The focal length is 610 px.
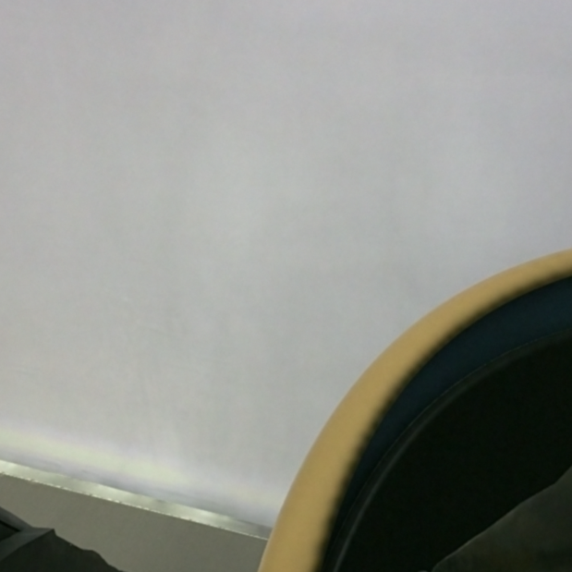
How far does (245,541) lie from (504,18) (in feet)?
1.072

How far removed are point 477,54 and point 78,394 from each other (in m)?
0.329

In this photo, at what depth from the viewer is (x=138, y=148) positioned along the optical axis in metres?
0.315

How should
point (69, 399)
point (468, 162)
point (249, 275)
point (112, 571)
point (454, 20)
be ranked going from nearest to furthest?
point (112, 571) < point (454, 20) < point (468, 162) < point (249, 275) < point (69, 399)

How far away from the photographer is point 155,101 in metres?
0.298

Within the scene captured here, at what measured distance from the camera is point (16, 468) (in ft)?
1.520

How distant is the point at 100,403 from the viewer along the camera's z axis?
422mm

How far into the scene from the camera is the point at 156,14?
27.7cm

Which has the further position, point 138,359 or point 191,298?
point 138,359

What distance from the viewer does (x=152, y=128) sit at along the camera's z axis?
307mm

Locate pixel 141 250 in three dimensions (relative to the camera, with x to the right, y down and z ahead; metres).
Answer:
(-0.081, -0.020, 0.347)

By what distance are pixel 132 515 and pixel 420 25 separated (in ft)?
1.121

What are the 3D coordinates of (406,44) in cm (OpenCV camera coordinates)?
(5.0, -10.0, 25.1)

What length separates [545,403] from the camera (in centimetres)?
14.7

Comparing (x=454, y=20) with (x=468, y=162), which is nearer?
(x=454, y=20)

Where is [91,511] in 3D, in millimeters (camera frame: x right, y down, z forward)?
(-129, 149, 413)

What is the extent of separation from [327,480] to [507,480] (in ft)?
0.324

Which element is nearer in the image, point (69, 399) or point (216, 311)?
point (216, 311)

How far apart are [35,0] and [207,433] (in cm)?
26.7

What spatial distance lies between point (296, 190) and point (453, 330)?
20.2 cm

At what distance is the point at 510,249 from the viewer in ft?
0.921

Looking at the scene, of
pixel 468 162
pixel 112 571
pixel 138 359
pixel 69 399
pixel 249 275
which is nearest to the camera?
pixel 112 571

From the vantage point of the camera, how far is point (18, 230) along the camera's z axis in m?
0.367
